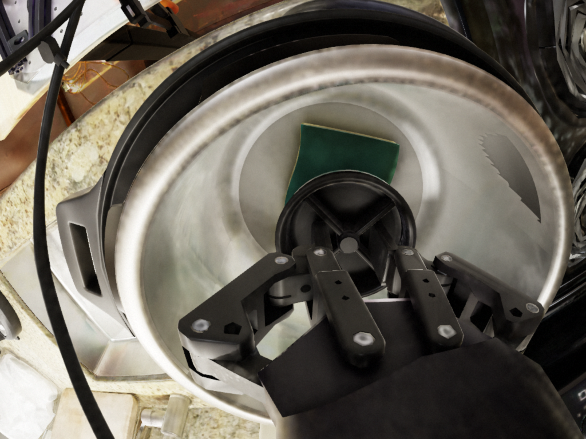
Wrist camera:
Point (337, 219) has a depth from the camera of seven inches.
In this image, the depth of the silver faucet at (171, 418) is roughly eighteen inches.
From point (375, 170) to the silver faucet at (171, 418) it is twenty-four inches.
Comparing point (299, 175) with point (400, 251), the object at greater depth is point (299, 175).
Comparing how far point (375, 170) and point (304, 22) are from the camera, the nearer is point (304, 22).
